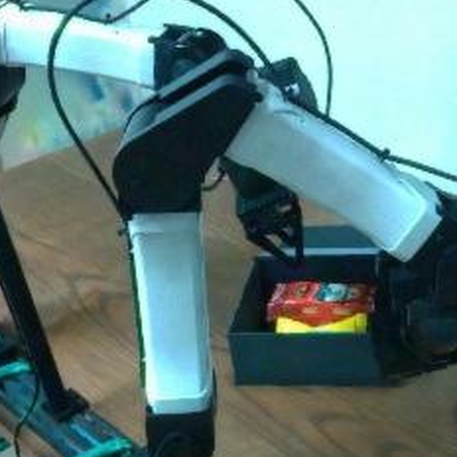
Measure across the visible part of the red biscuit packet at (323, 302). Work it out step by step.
Actual size ~ 15.0 cm
Opposite edges: (268, 307), (381, 298)
Apparent size = sqrt((381 - 268)**2 + (307 - 298)**2) = 113 px
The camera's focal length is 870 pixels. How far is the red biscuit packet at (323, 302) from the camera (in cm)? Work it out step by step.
Depth = focal length * actual size / apparent size = 870 * 15.0 / 113 = 115.5 cm
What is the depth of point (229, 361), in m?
1.124
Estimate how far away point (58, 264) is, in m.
1.387
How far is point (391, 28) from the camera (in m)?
1.512
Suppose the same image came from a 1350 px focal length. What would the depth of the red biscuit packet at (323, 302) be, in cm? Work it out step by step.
Depth = focal length * actual size / apparent size = 1350 * 15.0 / 113 = 179.2 cm
